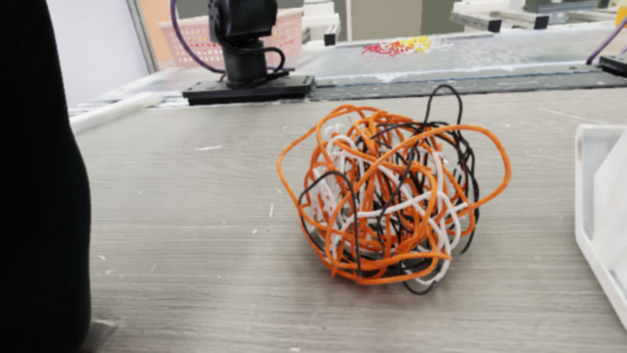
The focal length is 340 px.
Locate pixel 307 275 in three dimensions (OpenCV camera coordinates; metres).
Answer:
(-0.003, 0.054, 0.184)

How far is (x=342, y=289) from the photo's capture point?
17.3cm

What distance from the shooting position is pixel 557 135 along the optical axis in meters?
0.310

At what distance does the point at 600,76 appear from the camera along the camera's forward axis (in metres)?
0.455

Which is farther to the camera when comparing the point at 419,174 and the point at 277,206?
the point at 419,174

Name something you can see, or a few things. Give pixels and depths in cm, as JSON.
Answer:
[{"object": "orange cable", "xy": [367, 173], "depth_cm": 15.3}, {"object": "black cable", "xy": [380, 216], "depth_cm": 15.2}, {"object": "white cable", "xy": [439, 197], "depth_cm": 16.7}]

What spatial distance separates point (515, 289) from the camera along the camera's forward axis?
6.45 inches

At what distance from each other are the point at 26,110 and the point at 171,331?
4.40 inches

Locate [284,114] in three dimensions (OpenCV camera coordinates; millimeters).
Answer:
(-37, -80, 436)

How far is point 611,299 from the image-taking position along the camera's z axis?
151mm

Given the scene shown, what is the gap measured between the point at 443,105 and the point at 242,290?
0.340 meters

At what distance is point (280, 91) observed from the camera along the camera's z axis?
0.490 metres

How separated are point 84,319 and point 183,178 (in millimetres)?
161

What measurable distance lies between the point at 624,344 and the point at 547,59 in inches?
22.34

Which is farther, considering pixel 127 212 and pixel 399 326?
pixel 127 212

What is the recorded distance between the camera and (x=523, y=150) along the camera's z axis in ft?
0.953

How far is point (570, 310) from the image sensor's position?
0.497ft

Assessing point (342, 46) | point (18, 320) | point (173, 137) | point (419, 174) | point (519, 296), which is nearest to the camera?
point (18, 320)
